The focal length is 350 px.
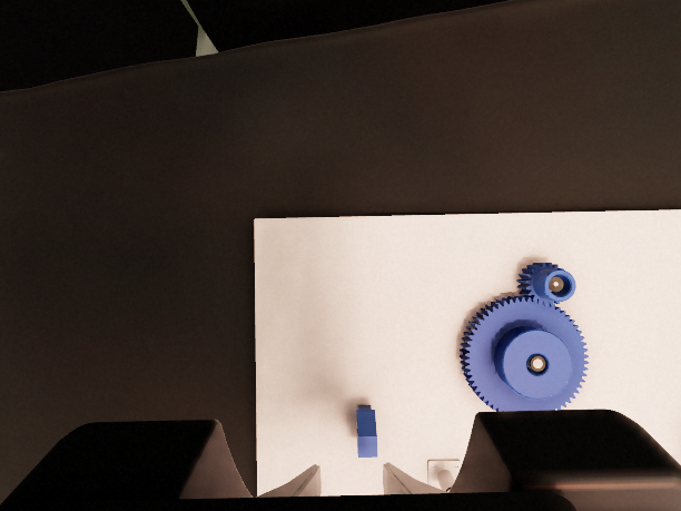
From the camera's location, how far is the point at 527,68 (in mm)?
196

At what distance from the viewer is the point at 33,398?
0.199m

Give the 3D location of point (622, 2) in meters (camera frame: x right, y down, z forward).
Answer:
(0.157, -0.141, 0.196)

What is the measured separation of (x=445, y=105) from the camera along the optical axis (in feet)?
0.651

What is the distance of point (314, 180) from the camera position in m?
0.202

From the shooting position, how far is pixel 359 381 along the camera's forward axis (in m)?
0.192

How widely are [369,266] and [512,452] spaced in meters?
0.155

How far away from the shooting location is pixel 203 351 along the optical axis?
0.659 ft

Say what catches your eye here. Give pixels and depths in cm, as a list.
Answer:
- small blue block (364, 450): 16.5 cm

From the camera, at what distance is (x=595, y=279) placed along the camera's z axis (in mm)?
190

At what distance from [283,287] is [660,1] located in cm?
26.4

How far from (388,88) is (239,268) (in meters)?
0.131

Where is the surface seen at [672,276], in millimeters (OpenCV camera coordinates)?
(179, 11, 189)

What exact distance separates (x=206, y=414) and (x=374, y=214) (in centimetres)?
14.7

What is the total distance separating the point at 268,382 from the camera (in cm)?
19.3
